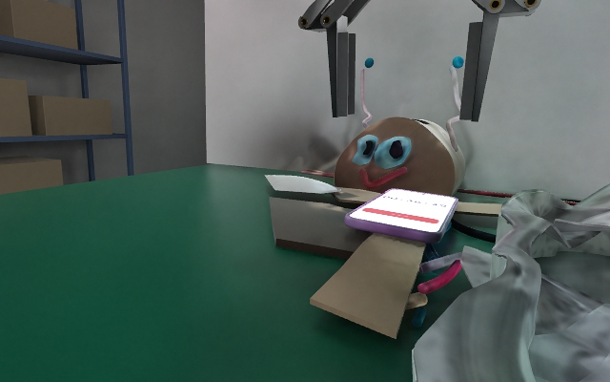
* **front-most of the flat cardboard cutout at 382,260, the white paper at 296,183:** The flat cardboard cutout.
* **true distance the flat cardboard cutout at 382,260 to the surface at 577,324:** 10.1 cm.
* **measured depth of the surface at 355,280:** 20.3 cm.
* **the smartphone at 396,208 ↔ the white paper at 296,183 distance:** 15.3 cm.
* **farther of the surface at 490,5 and the smartphone at 396,208:** The smartphone at 396,208.
* **larger camera distance the brown bug craft at 382,169 or the surface at 372,327:** The brown bug craft at 382,169.
